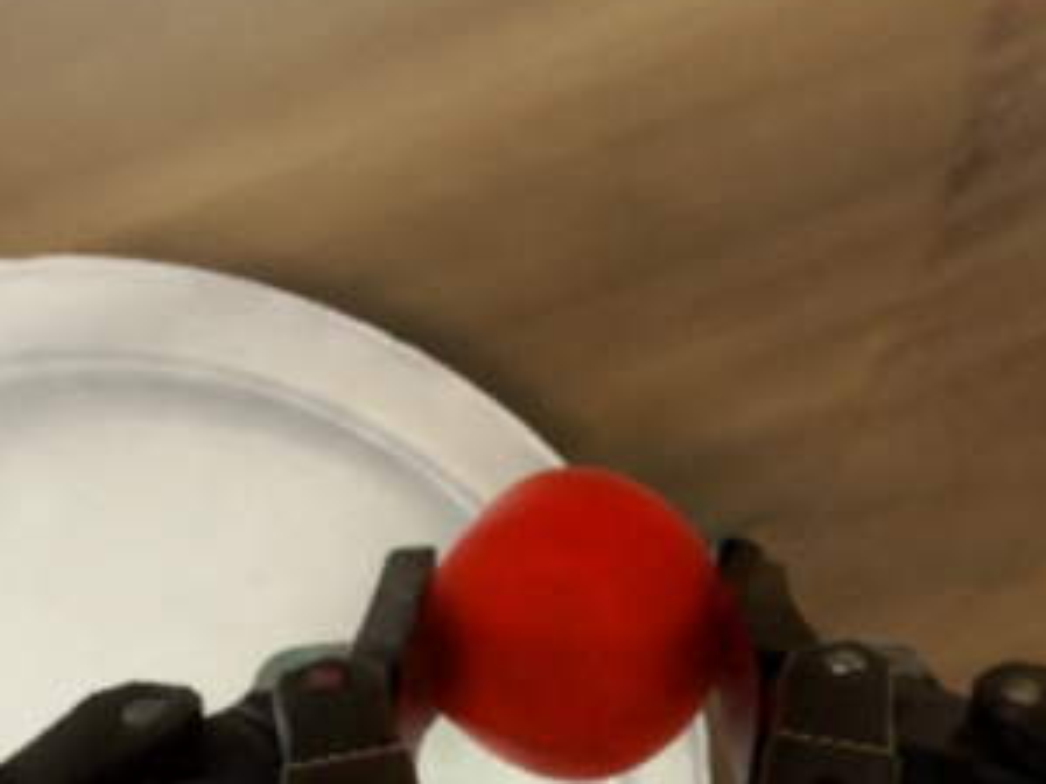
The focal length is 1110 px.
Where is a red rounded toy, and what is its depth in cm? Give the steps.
Location: (571, 607)
Endpoints: (508, 762), (645, 487)
Size in pixels = √((645 − 508)² + (762 − 487)²) = 307 px
Physical size ≈ 4.2 cm
Depth = focal length × physical size / size in pixels = 1110 × 4.2 / 307 = 15.2 cm
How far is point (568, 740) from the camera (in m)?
0.144
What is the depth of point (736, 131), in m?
0.189
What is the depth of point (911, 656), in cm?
13.6
